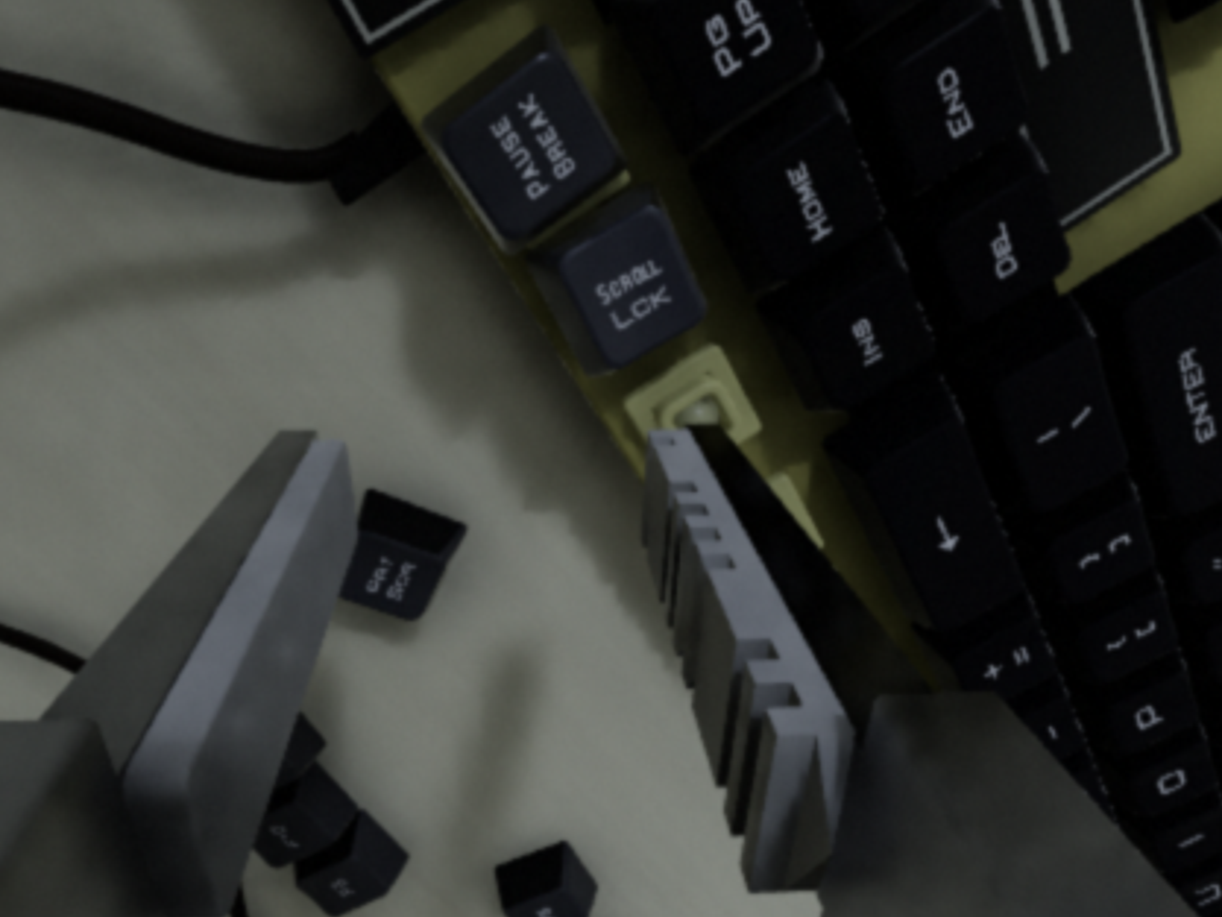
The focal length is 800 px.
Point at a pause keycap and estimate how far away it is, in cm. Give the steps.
Location: (502, 121)
Edges: (481, 71), (574, 208)
Size in pixels = sqrt((574 - 481)^2 + (208 - 71)^2) = 166 px
True size: about 1.7 cm
Depth = focal length * true size / size in pixels = 800 * 1.7 / 166 = 8.2 cm
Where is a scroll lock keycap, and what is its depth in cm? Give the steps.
Location: (640, 306)
Edges: (586, 217), (656, 347)
Size in pixels = sqrt((656 - 586)^2 + (347 - 217)^2) = 148 px
True size: about 1.8 cm
Depth = focal length * true size / size in pixels = 800 * 1.8 / 148 = 9.7 cm
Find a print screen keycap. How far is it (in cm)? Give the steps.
Location: (411, 540)
Edges: (378, 608), (417, 507)
Size in pixels = sqrt((417 - 378)^2 + (608 - 507)^2) = 108 px
True size: about 1.8 cm
Depth = focal length * true size / size in pixels = 800 * 1.8 / 108 = 13.3 cm
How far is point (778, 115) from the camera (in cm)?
9.0
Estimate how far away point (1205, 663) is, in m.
0.133
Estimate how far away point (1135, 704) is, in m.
0.133
